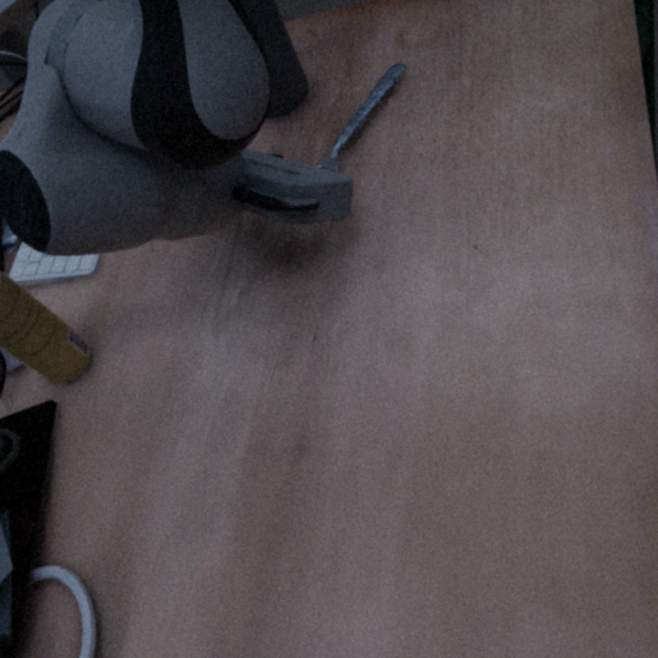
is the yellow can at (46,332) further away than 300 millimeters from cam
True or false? True.
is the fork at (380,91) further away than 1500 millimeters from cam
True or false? False.
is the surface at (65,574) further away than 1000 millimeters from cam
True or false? False.
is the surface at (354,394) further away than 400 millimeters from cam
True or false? True.
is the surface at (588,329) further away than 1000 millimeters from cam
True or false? False.
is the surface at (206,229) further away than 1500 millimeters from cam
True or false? False.
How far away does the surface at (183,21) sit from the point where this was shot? About 421 millimeters.
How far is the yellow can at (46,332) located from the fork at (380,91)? About 403 millimeters.
